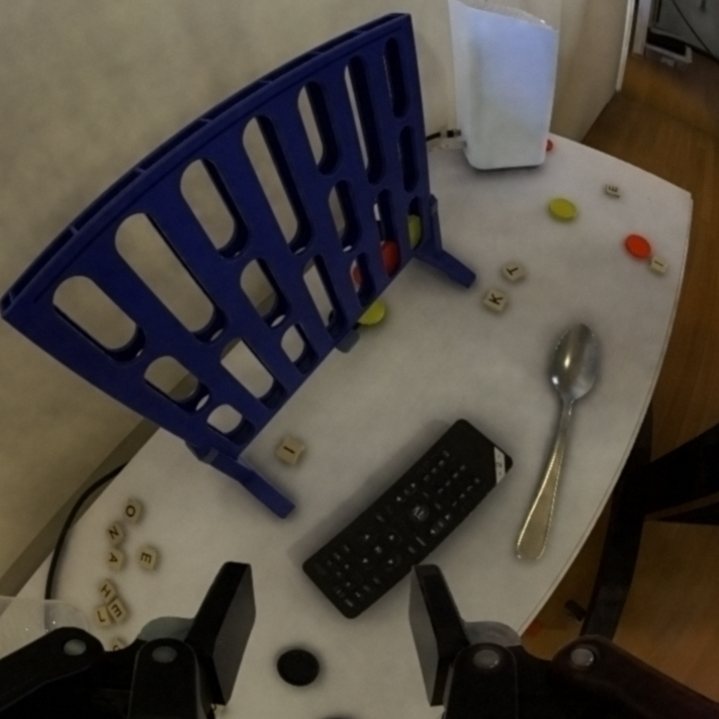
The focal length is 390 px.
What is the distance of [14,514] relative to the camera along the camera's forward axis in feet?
1.015

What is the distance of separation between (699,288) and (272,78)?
1.428 metres

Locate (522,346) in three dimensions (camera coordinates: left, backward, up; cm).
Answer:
(-14.3, -32.5, 0.9)

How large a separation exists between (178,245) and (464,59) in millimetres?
375

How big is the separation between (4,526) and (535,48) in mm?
795

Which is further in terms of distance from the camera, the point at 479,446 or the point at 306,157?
the point at 479,446

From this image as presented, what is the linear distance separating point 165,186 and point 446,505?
0.817ft

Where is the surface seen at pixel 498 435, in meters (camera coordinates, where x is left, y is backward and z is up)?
(-0.110, -0.295, -0.062)

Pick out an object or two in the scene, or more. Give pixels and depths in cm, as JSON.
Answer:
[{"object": "white router", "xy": [515, 69], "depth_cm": 30.0}, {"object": "black remote control", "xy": [435, 493], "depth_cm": 25.9}, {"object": "spoon", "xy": [578, 358], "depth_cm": 30.2}, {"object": "black disc", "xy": [294, 669], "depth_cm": 23.0}]

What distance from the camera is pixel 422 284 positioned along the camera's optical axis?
37.4 cm

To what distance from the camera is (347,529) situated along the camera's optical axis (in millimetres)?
258

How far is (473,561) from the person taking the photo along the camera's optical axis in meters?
0.255

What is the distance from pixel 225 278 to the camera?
17.8 cm

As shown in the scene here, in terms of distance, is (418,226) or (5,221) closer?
(5,221)

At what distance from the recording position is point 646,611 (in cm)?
61.5

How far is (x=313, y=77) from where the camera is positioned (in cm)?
14.8

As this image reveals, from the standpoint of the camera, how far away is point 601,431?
0.277 m

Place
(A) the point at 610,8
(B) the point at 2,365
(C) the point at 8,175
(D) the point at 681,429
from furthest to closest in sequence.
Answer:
(A) the point at 610,8, (D) the point at 681,429, (B) the point at 2,365, (C) the point at 8,175
